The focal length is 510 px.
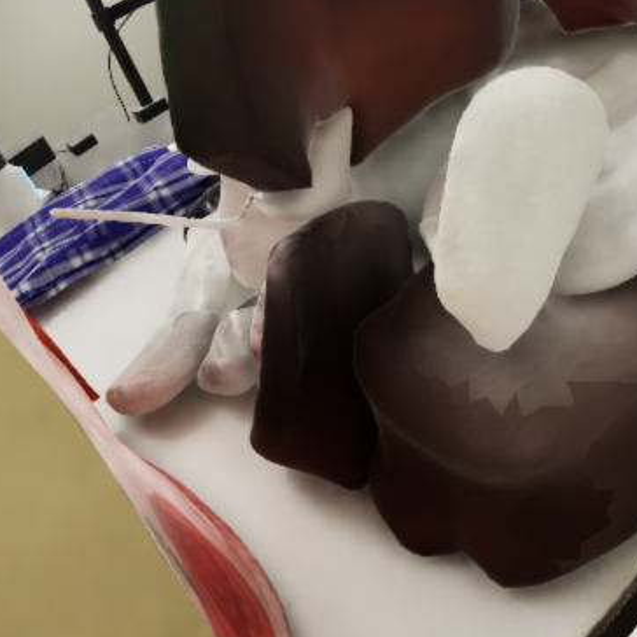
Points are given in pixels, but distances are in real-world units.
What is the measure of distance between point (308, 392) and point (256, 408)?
21 mm

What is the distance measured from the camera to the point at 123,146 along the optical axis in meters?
1.051

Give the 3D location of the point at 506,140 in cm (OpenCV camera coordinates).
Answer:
(3.3, -3.0, 8.0)

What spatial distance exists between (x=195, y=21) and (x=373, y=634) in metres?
0.214

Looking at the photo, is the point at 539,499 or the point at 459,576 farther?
the point at 459,576

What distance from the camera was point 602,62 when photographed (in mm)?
188

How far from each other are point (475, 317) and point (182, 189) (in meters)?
0.441

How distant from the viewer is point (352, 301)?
192 millimetres

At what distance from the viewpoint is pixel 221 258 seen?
32.2 cm

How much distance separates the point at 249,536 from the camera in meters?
0.210

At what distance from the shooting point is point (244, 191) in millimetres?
234

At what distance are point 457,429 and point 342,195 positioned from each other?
0.329 feet

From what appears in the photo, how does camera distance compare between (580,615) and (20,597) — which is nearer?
(20,597)

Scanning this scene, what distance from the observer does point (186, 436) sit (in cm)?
26.8

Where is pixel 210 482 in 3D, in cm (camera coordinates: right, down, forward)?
(-5.2, 8.1, 23.9)

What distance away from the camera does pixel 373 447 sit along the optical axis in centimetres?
20.3

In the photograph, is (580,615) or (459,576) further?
(459,576)
